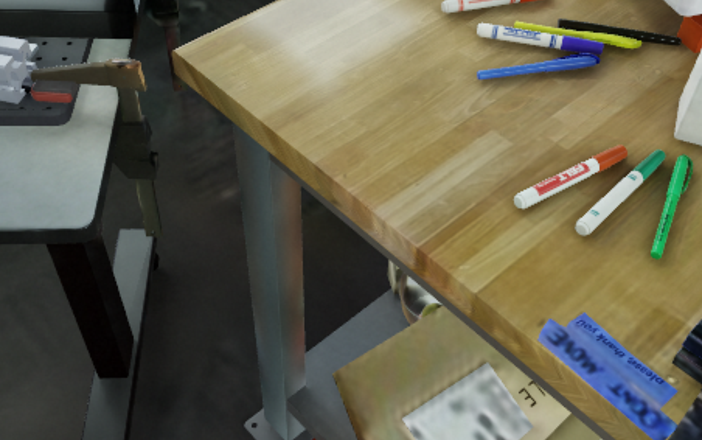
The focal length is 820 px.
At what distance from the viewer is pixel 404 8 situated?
3.063 ft

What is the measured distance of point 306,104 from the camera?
0.818 metres

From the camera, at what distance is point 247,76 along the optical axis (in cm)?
84.5

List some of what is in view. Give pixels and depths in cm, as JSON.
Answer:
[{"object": "green capped white marker", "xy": [590, 220], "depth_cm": 70.6}, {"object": "black marker", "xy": [645, 36], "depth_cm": 89.7}, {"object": "red capped white marker", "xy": [567, 179], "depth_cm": 74.0}, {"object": "orange capped white marker", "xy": [448, 6], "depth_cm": 91.8}]

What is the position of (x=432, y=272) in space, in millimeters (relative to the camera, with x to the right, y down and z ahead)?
(70, 45, 701)

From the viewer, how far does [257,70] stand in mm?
852

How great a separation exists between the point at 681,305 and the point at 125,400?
95.8cm

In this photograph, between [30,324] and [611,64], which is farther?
[30,324]

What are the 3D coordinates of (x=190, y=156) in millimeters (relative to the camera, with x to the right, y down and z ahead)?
(-362, -144, 1839)

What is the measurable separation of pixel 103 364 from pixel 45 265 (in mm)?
383

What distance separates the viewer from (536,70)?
2.801 ft

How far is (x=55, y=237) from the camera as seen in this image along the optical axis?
2.308ft

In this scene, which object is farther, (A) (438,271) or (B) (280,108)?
(B) (280,108)

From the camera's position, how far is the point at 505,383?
45.55 inches

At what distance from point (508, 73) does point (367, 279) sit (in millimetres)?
831

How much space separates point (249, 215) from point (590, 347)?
49.0 cm

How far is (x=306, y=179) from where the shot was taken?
789 millimetres

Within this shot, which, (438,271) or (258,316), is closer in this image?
(438,271)
